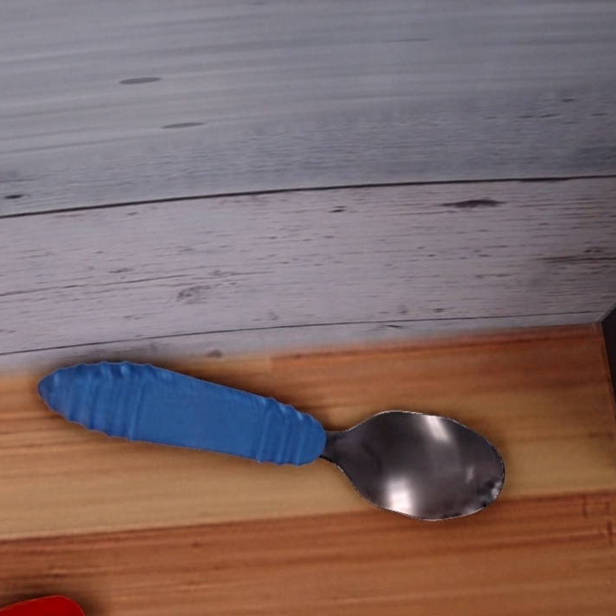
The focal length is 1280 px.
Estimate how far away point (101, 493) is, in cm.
37.6
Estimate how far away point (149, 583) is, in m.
0.369
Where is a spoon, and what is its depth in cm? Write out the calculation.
Position in the image: (464, 466)
Edge pixels: (51, 373), (502, 485)
Span in the image = √((502 - 51)² + (485 - 373)²) = 465 px
Real span ≈ 13.5 cm
Distance = focal length × real span / span in the image = 1280 × 13.5 / 465 = 37.2 cm
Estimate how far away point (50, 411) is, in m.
0.384
